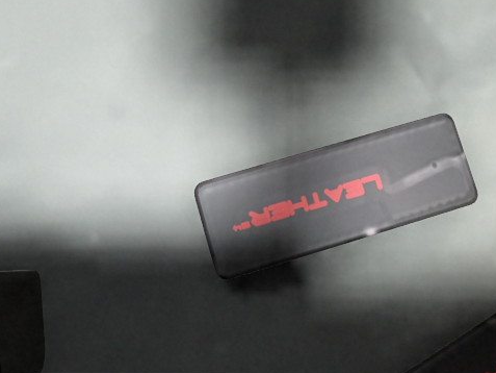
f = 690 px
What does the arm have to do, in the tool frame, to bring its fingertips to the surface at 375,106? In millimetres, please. Shift 13 mm right, 19 mm up and 76 mm forward.
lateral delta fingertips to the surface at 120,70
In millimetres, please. 49 mm left.
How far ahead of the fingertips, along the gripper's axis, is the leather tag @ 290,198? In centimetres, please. 6.2 cm ahead.
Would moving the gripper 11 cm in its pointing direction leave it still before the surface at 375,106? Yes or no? no
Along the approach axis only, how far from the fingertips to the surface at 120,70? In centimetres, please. Close to 7.2 cm.
